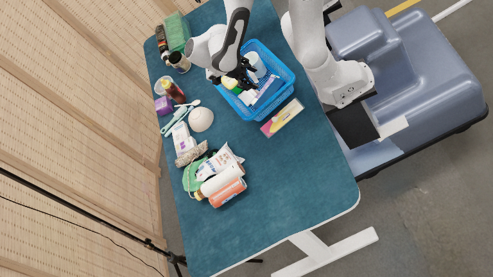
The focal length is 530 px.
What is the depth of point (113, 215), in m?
2.689
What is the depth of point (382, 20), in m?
2.196
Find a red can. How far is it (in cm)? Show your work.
Position in the image: (233, 188)
Opposite edges: (210, 203), (244, 180)
Span in pixels = √((244 − 210)² + (203 − 180)²) = 41 px
Actual span ≈ 15.9 cm
Distance = focal length × actual span ÷ span in pixels = 530 × 15.9 ÷ 41 = 205.5 cm
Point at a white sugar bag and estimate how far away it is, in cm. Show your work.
Position in the image: (221, 159)
Opposite edges: (201, 180), (233, 153)
Span in pixels = √((233 − 201)² + (180 − 153)²) = 42 px
Actual span ≈ 17.6 cm
Distance = focal length × actual span ÷ span in pixels = 530 × 17.6 ÷ 42 = 222.1 cm
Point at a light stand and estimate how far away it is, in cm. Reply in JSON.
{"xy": [171, 256], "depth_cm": 242.3}
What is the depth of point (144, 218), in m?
2.950
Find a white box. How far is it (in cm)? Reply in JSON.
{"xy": [180, 136], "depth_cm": 231.4}
